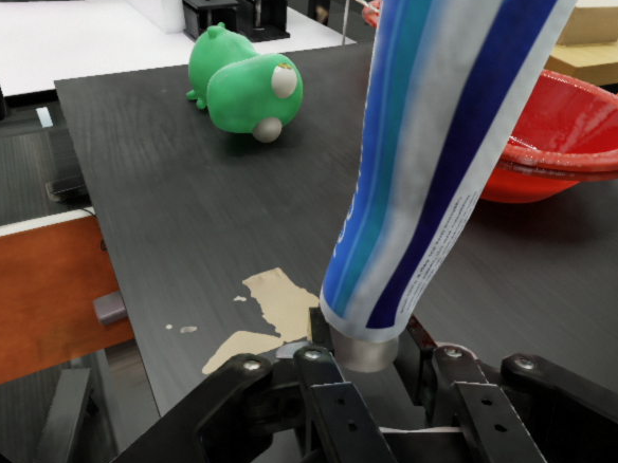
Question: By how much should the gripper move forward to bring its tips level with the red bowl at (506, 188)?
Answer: 12.4 centimeters

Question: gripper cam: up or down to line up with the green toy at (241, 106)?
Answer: up

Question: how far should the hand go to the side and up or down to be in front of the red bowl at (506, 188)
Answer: right: 11.8 centimeters; up: 4.3 centimeters

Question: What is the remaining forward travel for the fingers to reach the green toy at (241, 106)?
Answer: 16.7 centimeters

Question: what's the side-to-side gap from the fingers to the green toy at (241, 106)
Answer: left: 6.2 centimeters

